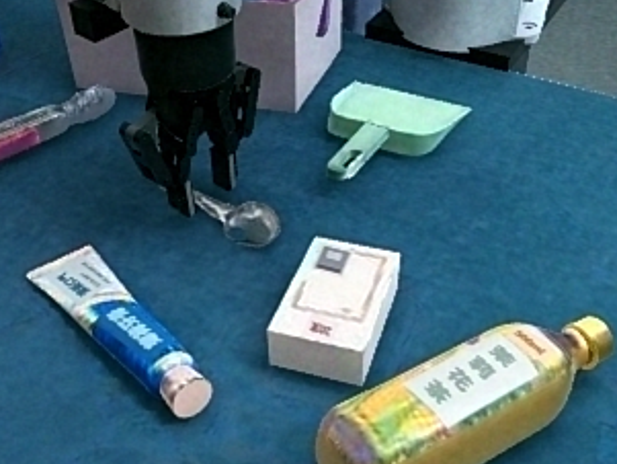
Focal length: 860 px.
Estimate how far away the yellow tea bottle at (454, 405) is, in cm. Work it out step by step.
Physical span ≈ 7.1 cm
Edges: (431, 359), (483, 463)
Apparent span = √((483 - 431)² + (463 - 359)²) = 116 px
Distance from the camera = focal length × physical span / apparent span = 860 × 7.1 / 116 = 52.6 cm
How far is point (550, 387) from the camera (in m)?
0.527
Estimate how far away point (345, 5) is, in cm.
108.0
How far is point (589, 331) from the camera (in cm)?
57.0
